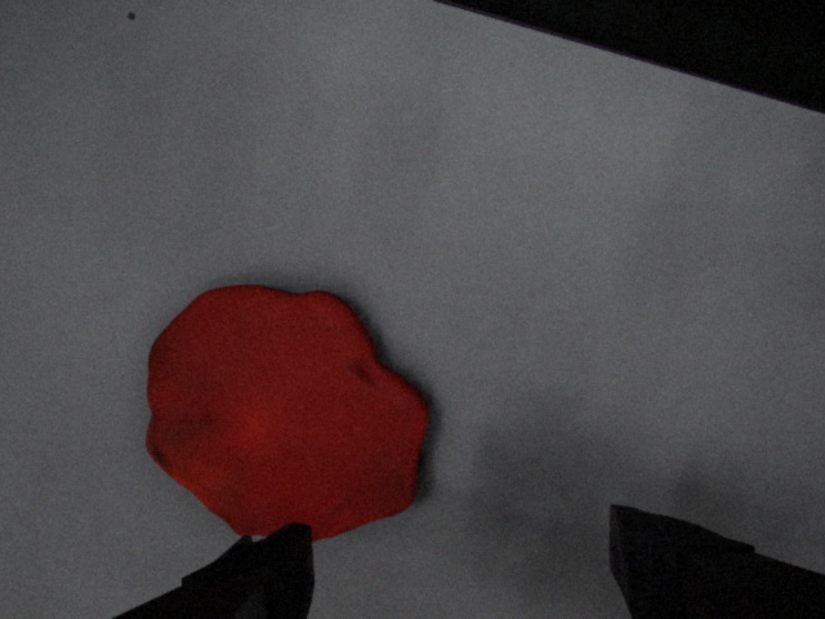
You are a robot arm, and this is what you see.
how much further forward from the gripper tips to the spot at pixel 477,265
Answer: 5.8 cm
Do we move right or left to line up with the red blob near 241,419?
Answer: left
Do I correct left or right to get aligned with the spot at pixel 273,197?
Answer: left
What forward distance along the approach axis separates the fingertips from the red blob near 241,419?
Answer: 6.2 cm
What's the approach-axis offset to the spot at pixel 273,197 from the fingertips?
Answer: 7.0 cm
